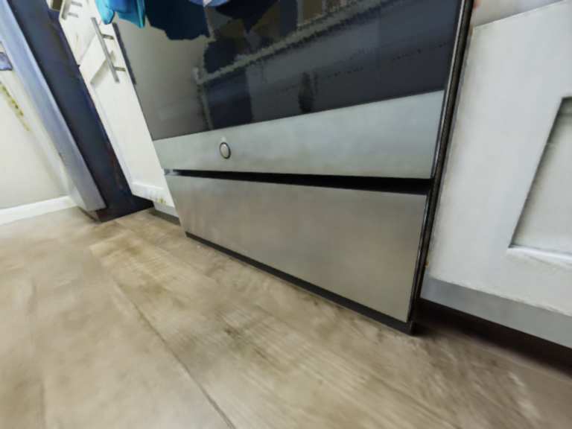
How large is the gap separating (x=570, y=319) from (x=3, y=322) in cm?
108.0

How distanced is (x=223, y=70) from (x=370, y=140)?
11.67 inches

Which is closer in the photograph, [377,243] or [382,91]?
[382,91]

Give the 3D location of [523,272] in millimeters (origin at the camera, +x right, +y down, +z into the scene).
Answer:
(268, 65, 226)

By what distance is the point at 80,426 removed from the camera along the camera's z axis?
0.271 m

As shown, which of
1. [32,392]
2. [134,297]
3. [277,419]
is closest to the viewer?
[277,419]

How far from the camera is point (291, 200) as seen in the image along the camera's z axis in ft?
1.226

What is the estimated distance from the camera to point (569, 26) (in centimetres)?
15.6

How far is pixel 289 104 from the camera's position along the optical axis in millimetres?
307

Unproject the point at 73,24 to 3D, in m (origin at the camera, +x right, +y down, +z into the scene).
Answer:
(-0.777, -0.693, 0.733)

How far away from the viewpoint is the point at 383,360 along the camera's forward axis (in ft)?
0.996

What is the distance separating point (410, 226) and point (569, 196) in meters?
0.134

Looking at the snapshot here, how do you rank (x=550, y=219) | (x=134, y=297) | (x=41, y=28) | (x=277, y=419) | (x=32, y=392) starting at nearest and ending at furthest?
1. (x=550, y=219)
2. (x=277, y=419)
3. (x=32, y=392)
4. (x=134, y=297)
5. (x=41, y=28)

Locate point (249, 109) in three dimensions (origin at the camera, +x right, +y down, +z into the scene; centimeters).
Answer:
(-6.6, -18.7, 35.9)

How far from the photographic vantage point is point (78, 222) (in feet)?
3.681

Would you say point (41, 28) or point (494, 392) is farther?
point (41, 28)

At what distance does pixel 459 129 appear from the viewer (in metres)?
0.215

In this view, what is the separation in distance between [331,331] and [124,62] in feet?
2.898

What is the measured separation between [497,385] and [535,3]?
1.376 ft

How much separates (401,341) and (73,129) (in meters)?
1.448

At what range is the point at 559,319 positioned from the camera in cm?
28.7

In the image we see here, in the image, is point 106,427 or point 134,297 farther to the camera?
point 134,297

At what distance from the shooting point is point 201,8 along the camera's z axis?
1.119 ft
